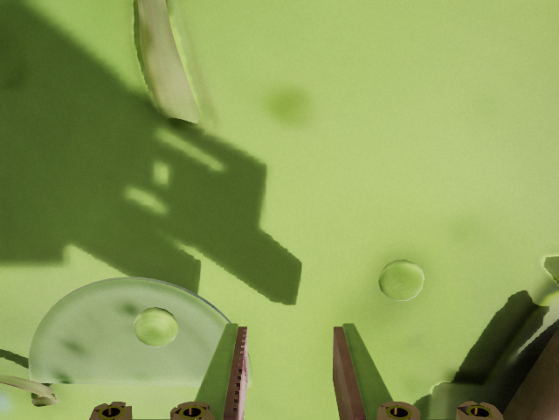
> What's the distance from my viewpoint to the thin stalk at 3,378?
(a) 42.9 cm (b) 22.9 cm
(b) 22.9 cm
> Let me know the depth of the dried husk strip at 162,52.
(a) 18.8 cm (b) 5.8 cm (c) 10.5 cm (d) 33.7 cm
(a) 18.8 cm
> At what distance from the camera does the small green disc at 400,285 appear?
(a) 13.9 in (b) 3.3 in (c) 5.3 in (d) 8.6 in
(d) 8.6 in
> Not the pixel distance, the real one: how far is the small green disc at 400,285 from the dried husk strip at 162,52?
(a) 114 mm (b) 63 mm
(a) 114 mm
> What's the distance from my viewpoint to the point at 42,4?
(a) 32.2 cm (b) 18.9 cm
(b) 18.9 cm
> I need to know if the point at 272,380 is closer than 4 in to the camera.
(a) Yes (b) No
(b) No
